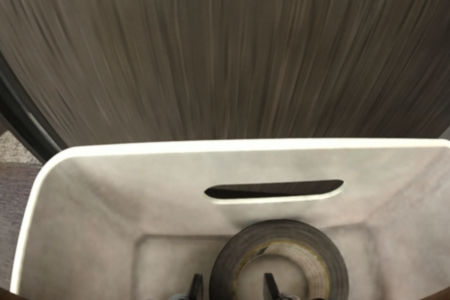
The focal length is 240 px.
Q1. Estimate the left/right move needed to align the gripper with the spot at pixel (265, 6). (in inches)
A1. 1.6in to the right

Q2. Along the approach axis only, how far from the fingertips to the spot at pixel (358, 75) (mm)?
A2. 157mm

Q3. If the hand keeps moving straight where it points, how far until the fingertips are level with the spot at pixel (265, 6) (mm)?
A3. 90mm

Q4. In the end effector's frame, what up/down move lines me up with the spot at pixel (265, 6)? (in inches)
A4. 10.8in up

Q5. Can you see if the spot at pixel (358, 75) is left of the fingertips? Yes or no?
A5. no

